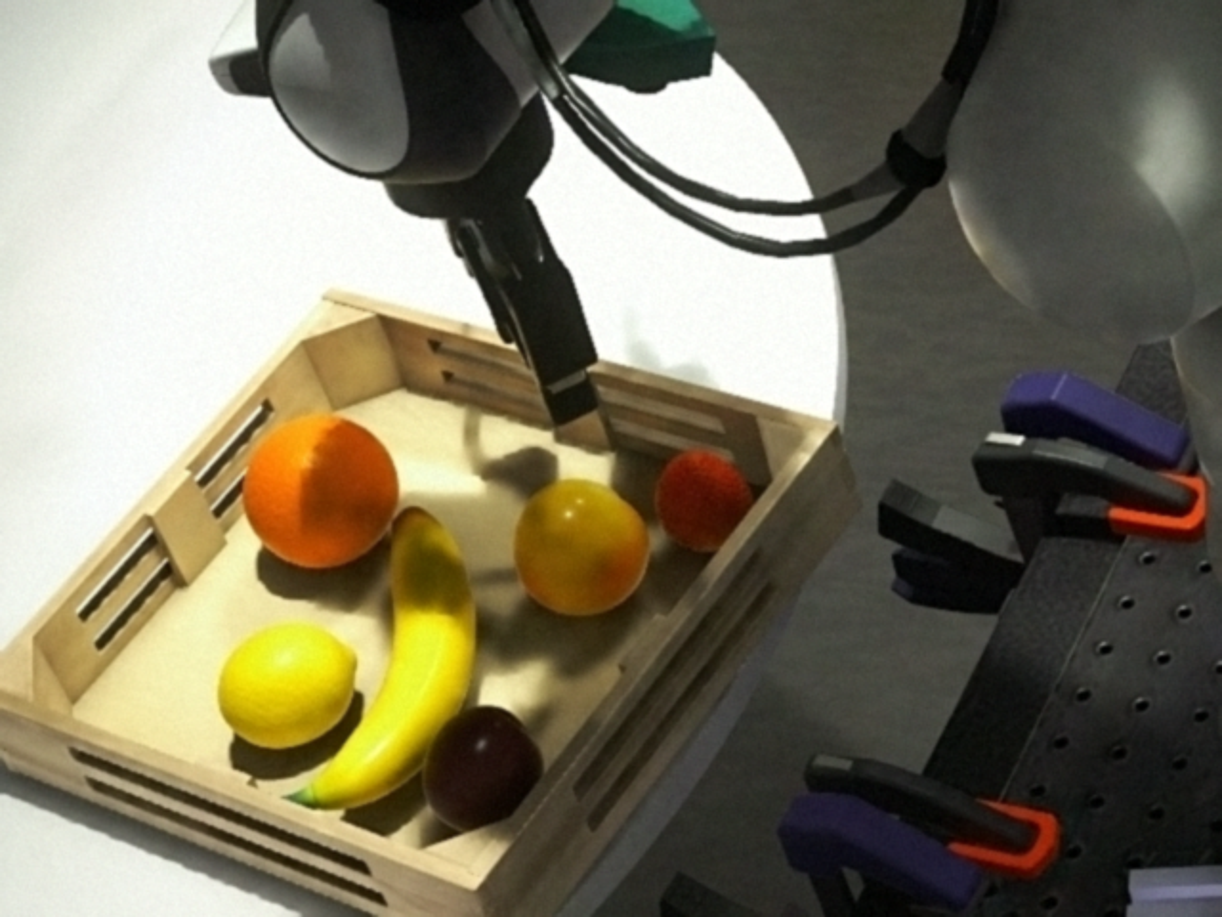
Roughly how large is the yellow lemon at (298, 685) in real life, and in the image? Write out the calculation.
Physical size: about 6.0 cm
Edges: (217, 685), (354, 685)
Apparent size = 354 - 217 = 137 px
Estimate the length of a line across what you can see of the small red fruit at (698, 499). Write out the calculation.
Physical size: about 4.3 cm
Edges: (670, 538), (727, 462)
Apparent size = sqrt((727 - 670)^2 + (538 - 462)^2) = 95 px
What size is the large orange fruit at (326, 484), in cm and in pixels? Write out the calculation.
Physical size: about 7.2 cm
Edges: (265, 546), (376, 435)
Apparent size = sqrt((376 - 265)^2 + (546 - 435)^2) = 157 px
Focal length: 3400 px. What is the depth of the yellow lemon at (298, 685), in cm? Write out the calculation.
Depth = focal length * physical size / apparent size = 3400 * 6.0 / 137 = 148.9 cm
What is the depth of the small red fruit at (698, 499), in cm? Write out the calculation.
Depth = focal length * physical size / apparent size = 3400 * 4.3 / 95 = 153.9 cm
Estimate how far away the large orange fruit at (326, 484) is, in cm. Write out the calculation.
Depth = focal length * physical size / apparent size = 3400 * 7.2 / 157 = 155.9 cm
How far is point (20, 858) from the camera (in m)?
1.521
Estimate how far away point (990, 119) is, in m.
1.002
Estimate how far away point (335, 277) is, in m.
1.762
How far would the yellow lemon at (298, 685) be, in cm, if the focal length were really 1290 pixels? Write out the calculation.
Depth = focal length * physical size / apparent size = 1290 * 6.0 / 137 = 56.5 cm
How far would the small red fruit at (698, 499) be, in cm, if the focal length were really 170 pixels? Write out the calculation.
Depth = focal length * physical size / apparent size = 170 * 4.3 / 95 = 7.7 cm
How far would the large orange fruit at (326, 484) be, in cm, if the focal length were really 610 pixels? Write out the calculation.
Depth = focal length * physical size / apparent size = 610 * 7.2 / 157 = 28.0 cm
